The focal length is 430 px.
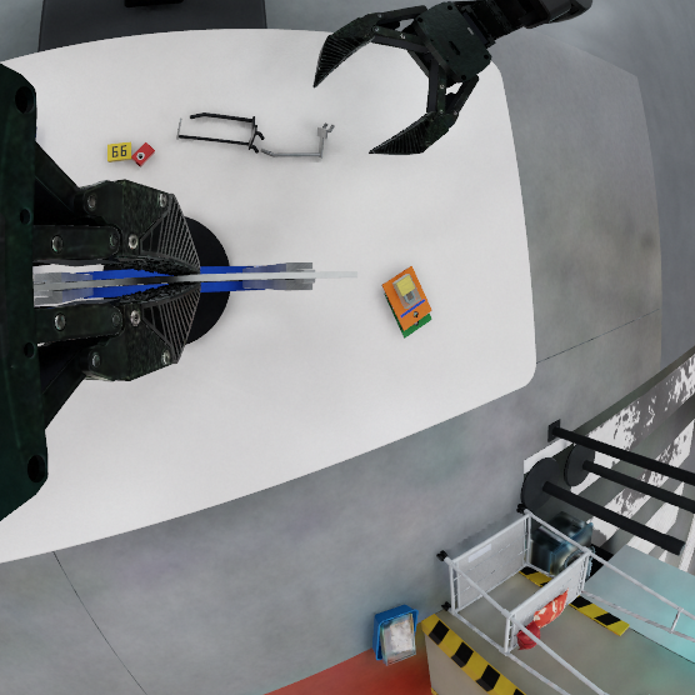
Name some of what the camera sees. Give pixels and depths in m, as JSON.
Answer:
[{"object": "orange blister package", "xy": [398, 293], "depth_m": 0.569}, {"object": "rack", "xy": [521, 615], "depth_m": 1.463}, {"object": "panel", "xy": [308, 274], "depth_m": 0.201}, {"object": "blue bin", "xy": [384, 629], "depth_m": 1.680}]

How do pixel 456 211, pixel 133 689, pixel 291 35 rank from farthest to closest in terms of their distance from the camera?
pixel 133 689
pixel 456 211
pixel 291 35

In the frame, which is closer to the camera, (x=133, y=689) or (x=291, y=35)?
(x=291, y=35)

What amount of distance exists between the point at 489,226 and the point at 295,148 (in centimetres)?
33.5

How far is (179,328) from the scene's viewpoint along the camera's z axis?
16.2cm

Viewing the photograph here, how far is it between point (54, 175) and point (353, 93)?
0.531m

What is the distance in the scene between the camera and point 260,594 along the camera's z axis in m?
1.453

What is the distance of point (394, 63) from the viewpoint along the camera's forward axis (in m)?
0.535

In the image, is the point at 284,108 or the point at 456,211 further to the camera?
the point at 456,211

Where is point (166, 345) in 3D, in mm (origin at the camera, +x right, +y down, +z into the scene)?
(-67, -1, 150)

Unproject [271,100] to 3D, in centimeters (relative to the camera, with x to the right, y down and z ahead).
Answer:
(-9.9, -30.7, 47.4)

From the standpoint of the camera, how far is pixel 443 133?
36.7cm

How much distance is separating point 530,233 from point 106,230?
194.8 centimetres

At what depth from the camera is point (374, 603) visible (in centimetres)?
170.6

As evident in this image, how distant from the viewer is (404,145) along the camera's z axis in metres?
0.371

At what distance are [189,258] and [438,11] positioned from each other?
13.22 inches

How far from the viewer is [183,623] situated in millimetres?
1327

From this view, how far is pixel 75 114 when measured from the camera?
37.7 centimetres
